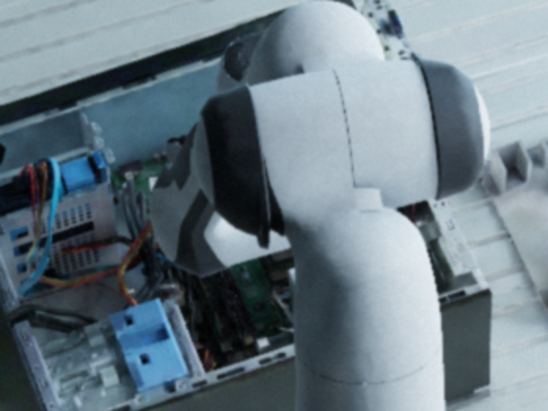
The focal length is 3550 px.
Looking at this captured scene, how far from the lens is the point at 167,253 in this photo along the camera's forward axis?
3001mm

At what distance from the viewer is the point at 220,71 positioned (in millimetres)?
3016

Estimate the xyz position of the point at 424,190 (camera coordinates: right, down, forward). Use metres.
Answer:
(0.111, -0.011, 2.612)

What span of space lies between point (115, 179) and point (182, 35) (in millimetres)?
192

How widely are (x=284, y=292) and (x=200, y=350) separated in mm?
114

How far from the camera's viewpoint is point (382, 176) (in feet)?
8.50

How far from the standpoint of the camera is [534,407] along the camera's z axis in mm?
3223

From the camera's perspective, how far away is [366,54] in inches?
105.35

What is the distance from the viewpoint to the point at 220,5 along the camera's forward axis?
349.1 centimetres

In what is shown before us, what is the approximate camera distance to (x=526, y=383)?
3251mm

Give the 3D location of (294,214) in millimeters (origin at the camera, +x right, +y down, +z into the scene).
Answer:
(15, 6, 2587)

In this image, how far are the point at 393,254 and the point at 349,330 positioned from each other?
0.211 ft

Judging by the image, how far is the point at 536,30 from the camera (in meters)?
3.46

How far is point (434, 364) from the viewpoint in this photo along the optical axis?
2619mm

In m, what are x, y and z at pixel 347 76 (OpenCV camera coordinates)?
(0.054, -0.095, 2.608)
